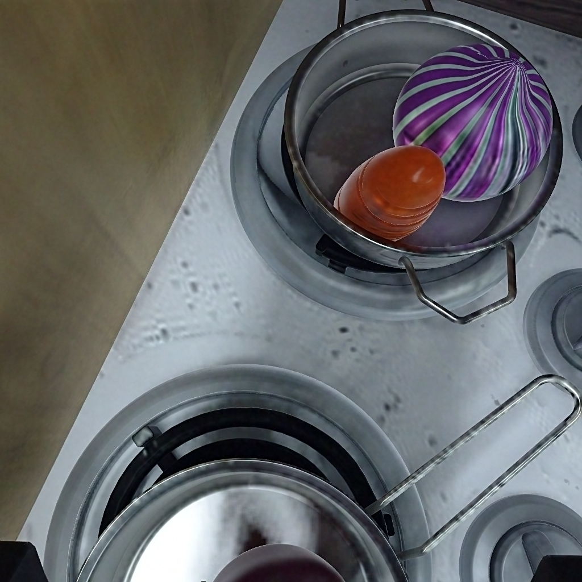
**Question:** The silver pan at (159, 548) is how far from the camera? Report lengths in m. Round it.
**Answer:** About 0.18 meters.

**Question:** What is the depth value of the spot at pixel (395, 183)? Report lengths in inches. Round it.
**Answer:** About 6 inches.

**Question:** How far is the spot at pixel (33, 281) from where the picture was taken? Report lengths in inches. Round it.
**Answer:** About 6 inches.

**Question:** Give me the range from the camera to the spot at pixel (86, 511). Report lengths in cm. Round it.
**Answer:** About 20 centimeters.

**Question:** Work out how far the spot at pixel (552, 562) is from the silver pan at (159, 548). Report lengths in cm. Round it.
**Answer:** About 16 centimeters.

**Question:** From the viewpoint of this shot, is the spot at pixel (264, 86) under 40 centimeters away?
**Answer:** Yes.

